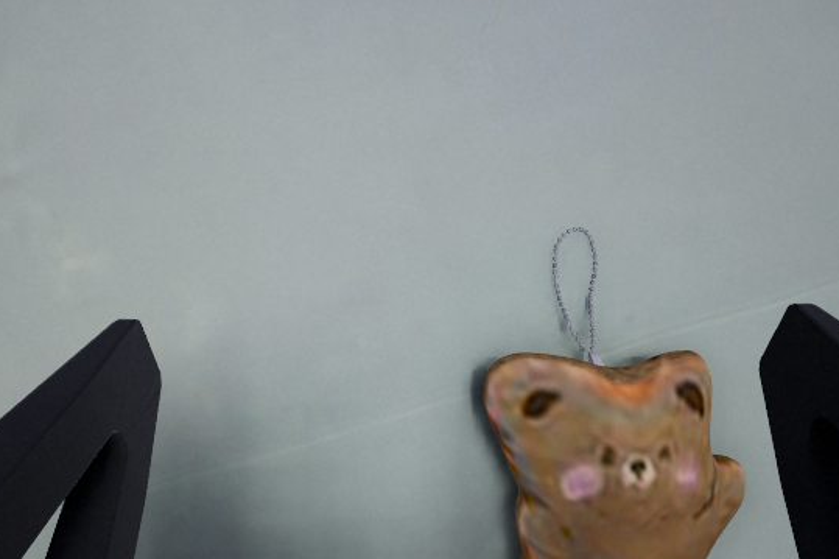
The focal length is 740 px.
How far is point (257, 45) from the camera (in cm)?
25.2
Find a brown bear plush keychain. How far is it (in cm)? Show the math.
Position in the image: (637, 435)
Opposite edges: (492, 427), (711, 376)
Span in pixels = √((711 - 492)² + (427 - 376)²) = 225 px
Actual span ≈ 7.2 cm
Depth = focal length × actual span / span in pixels = 740 × 7.2 / 225 = 23.7 cm
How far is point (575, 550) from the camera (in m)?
0.22
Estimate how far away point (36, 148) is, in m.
0.24
